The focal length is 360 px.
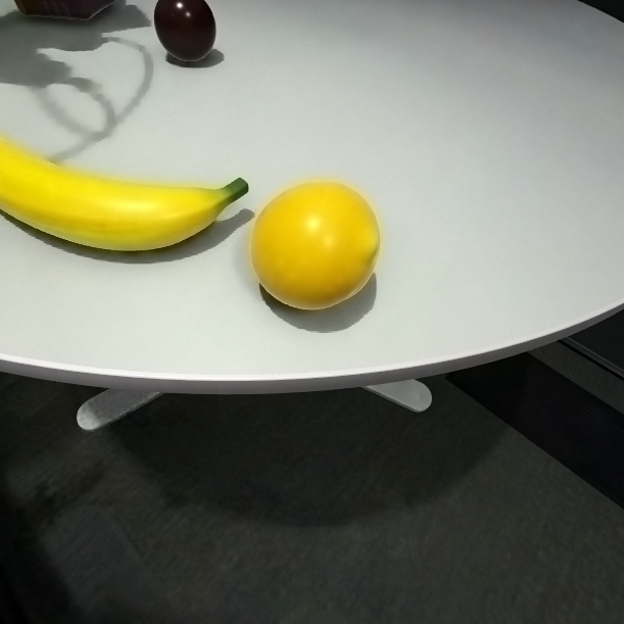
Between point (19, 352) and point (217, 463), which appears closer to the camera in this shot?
point (19, 352)

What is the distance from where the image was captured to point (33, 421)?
2.653 feet

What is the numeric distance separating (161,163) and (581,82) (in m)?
0.42

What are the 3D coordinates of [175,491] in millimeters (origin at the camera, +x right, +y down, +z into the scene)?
(-305, 385, 774)

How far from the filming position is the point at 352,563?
754mm

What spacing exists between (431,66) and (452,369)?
34.0cm

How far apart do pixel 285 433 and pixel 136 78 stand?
0.76m

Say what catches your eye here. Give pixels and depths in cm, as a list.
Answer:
- round fruit [334, 260]: 14.1 cm
- dark red toy plum [190, 21]: 29.3 cm
- yellow banana [117, 207]: 16.2 cm

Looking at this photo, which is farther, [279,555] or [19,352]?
[279,555]

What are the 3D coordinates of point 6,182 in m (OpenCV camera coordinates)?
(-0.152, -0.064, 0.164)

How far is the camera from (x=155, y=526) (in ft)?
2.41

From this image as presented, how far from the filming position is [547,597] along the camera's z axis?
0.77m

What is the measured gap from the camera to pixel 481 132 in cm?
30.2

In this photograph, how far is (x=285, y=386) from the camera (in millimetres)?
162

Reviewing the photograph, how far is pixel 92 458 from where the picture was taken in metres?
0.79

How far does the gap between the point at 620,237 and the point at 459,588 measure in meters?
0.79

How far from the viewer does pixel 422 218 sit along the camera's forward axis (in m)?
0.23

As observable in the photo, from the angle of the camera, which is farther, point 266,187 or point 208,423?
point 208,423
